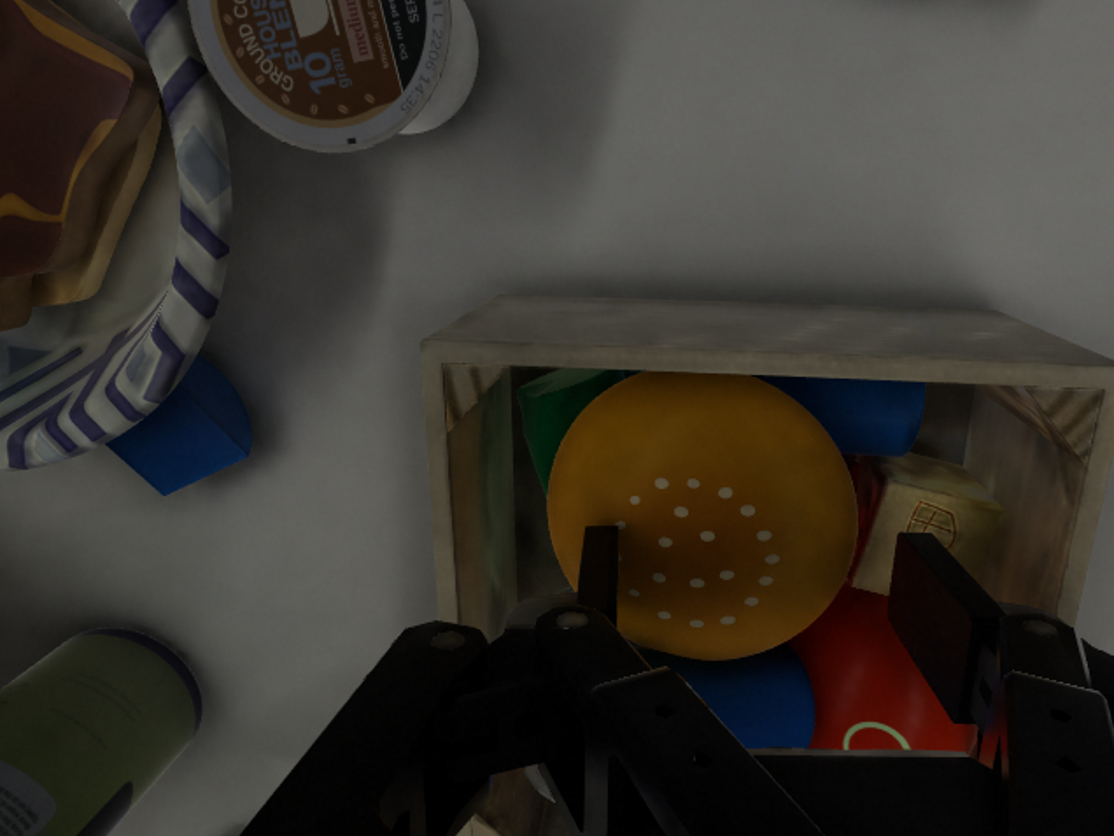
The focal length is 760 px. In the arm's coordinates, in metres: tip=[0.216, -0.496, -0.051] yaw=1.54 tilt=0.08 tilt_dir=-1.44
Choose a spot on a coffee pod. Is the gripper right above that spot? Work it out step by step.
Coffee pod: at (372, 56)
Spot straight below the gripper: (748, 542)
Gap right in the image ≈ -0.079 m
Gap up in the image ≈ 0.101 m
Image right, in the arm's axes = (cos(yaw), sin(yaw)) = (cos(1.54), sin(1.54)) = (0.031, 1.000)
Image up, in the arm's axes = (-sin(yaw), cos(yaw)) = (-1.000, 0.031)
Move = gap right × image right + gap up × image up = -0.079 × (0.031, 1.000) + 0.101 × (-1.000, 0.031) = (-0.103, -0.076) m
New position = tip + move = (0.216, -0.496) + (-0.103, -0.076) = (0.113, -0.572) m
Distance to move = √((-0.103)² + (-0.076)²) = 0.128 m
Lined up (within 0.02 m)? 0.128 ≥ 0.02, so no
